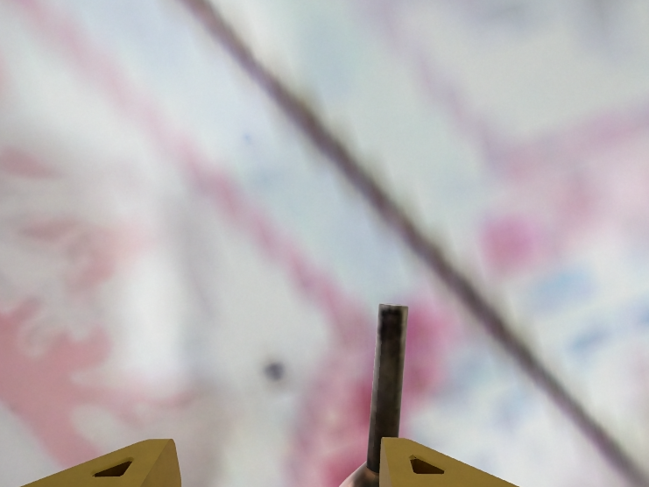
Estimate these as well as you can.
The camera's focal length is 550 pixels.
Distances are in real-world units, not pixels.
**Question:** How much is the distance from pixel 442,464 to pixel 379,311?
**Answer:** 6.9 cm

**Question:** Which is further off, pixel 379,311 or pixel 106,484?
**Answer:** pixel 379,311

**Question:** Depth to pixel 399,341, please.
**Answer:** 15.0 cm

